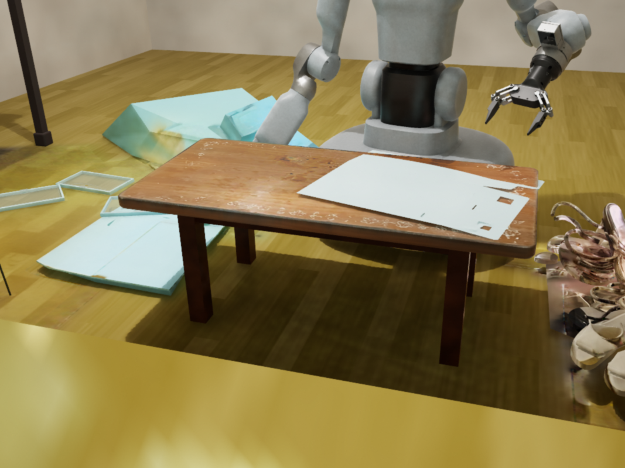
Prompt: Give me the range from the camera to the spot at pixel x=168, y=233.
1: 188 cm 2: 129 cm
Response: 1

Prompt: distance from the black strappy shoe @ x=581, y=316 to the clear framed panel @ x=55, y=193?
1: 19 cm 2: 81 cm 3: 170 cm 4: 39 cm
Response: 3

Prompt: What's the range from the camera to the strappy sandals @ x=612, y=265?
1: 150 cm 2: 241 cm
Response: 1

Prompt: Find the distance between the black strappy shoe @ x=581, y=316 and the camera.
1: 80 cm 2: 27 cm 3: 139 cm 4: 46 cm
Response: 3

Prompt: Can you tell how far the clear framed panel @ x=55, y=193 is from the camera?
1: 483 cm 2: 221 cm
Response: 2

Prompt: What depth would a depth sensor at the camera report for the spot at pixel x=280, y=119?
1: 89 cm 2: 190 cm
Response: 2

Prompt: So how far away from us is the spot at pixel x=470, y=238 in this picture?
1: 331 cm 2: 559 cm 3: 116 cm 4: 196 cm
Response: 3

Prompt: Which sits closer to the camera, the spot at pixel x=539, y=11 or the spot at pixel x=178, y=99, in this frame?
1: the spot at pixel x=539, y=11 2: the spot at pixel x=178, y=99
Response: 1

